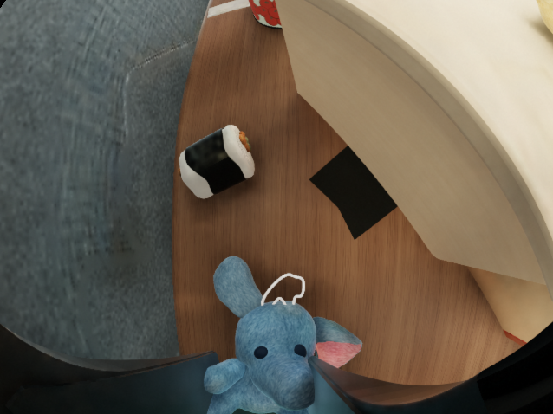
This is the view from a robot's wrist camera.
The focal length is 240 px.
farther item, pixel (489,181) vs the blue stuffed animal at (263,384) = The blue stuffed animal at (263,384)
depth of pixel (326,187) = 13.6cm
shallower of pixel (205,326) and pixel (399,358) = Pixel (399,358)
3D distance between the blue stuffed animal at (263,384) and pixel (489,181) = 9.2cm
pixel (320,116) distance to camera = 14.1cm
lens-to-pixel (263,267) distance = 13.9cm
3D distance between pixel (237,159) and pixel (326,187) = 5.1cm
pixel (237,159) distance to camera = 12.0cm
